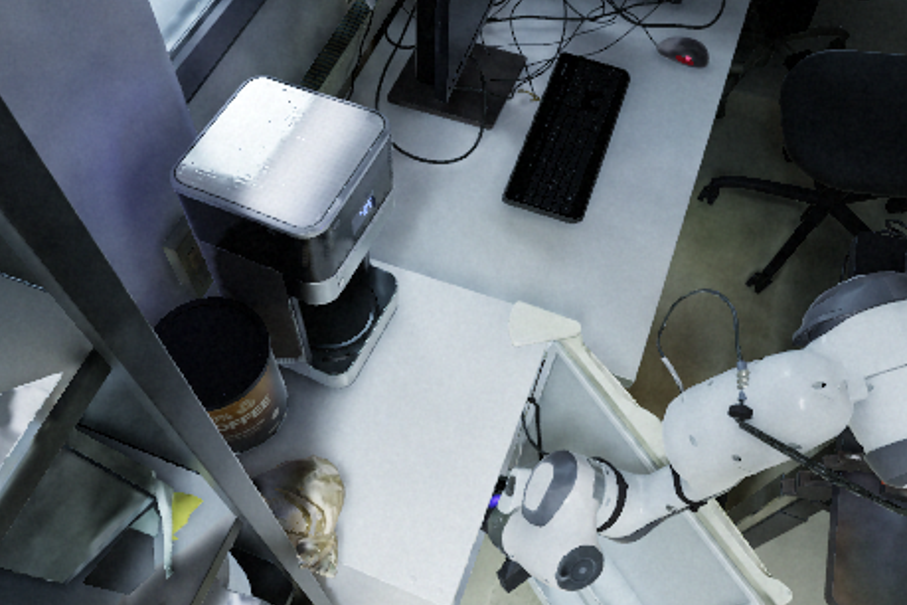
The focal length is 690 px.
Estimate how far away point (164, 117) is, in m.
0.848
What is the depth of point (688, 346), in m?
1.986
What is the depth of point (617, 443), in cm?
106.3
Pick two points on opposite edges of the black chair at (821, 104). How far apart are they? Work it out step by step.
Real size ≈ 47.7 cm
Opposite edges: (796, 53), (867, 199)
Size in the image = √((867 − 796)² + (199 − 53)²) = 162 px
